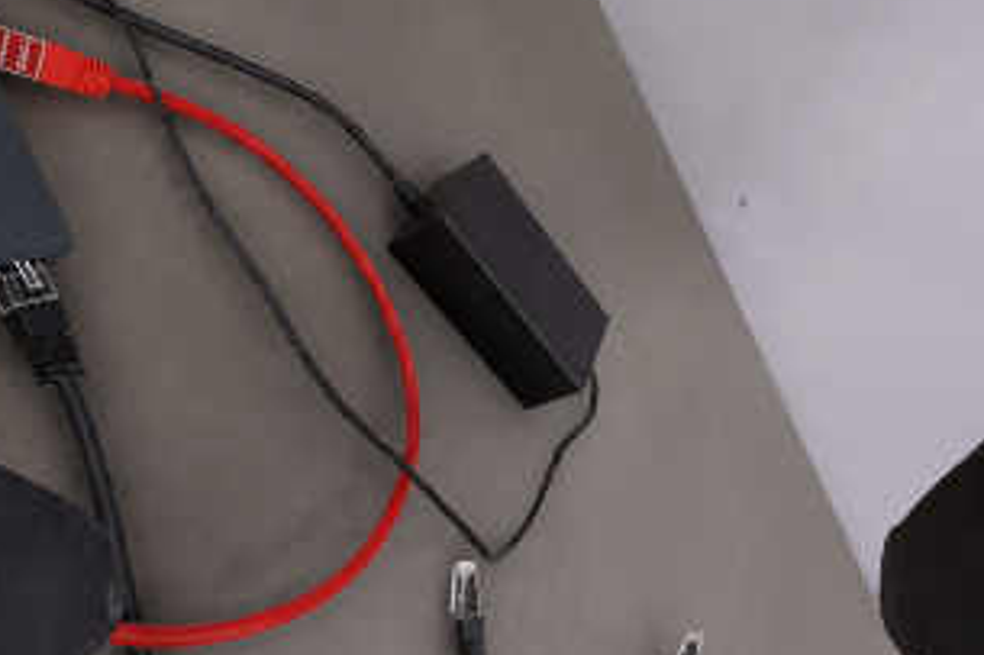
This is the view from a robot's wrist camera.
Tell me which of the black power adapter and the red cable plug at pixel 46,62 is more distant from the lens. Reply in plain English.
Answer: Out of the black power adapter and the red cable plug at pixel 46,62, the one further from the camera is the black power adapter.
